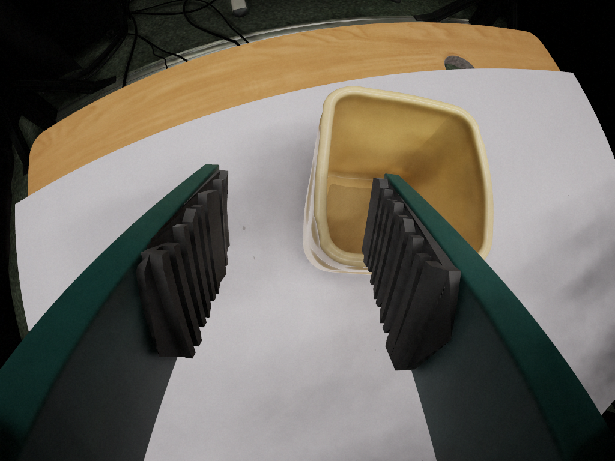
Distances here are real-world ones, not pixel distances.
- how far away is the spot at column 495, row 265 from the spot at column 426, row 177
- ~117 mm.
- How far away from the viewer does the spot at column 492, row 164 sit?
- ~239 mm.
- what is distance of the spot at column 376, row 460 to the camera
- ~192 mm.
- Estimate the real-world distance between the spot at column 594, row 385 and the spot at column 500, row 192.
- ~303 mm.
